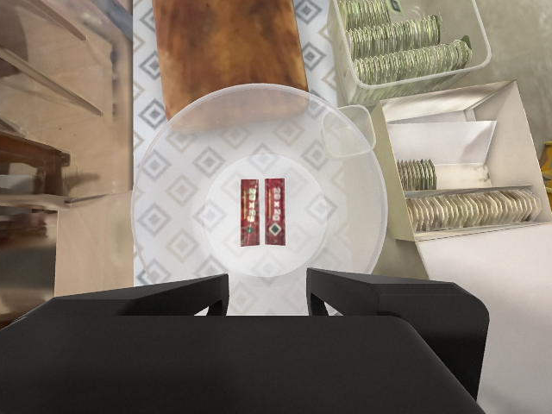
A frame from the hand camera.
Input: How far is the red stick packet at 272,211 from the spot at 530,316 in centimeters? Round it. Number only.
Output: 27
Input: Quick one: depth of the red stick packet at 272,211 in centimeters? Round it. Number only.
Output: 31
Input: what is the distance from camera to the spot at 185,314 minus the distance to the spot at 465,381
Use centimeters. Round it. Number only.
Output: 2
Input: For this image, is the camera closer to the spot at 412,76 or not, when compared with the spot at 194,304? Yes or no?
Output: no
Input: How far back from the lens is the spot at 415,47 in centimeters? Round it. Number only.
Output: 30
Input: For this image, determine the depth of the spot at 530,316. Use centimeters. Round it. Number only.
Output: 22
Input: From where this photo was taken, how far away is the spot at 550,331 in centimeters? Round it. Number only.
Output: 21
